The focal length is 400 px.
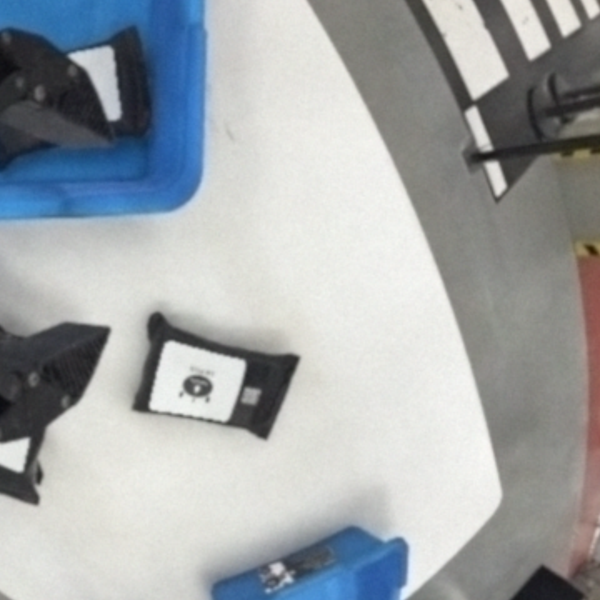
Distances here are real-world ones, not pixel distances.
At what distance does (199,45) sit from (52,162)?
13.8cm

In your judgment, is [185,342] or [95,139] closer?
[95,139]

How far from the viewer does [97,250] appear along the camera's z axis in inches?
10.43

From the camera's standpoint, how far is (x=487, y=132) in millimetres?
1530

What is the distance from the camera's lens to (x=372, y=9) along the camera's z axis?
3.818 ft

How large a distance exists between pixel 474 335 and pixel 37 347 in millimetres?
1779

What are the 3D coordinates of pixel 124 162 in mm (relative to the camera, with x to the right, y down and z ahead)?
(-130, -100, 259)

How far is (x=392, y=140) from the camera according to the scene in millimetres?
1284

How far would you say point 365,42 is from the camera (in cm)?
117.3

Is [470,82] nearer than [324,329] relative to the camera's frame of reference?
No

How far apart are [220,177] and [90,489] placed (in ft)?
0.968

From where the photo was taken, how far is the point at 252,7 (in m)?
0.280

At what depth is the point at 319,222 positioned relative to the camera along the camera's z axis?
13.62 inches

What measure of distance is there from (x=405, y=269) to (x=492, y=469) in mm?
426

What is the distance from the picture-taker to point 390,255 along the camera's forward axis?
1.280 ft

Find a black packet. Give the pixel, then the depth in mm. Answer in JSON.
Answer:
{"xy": [192, 392], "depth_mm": 286}

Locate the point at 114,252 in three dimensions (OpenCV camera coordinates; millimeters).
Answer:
(-138, -33, 271)

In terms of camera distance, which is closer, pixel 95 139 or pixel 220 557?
pixel 95 139
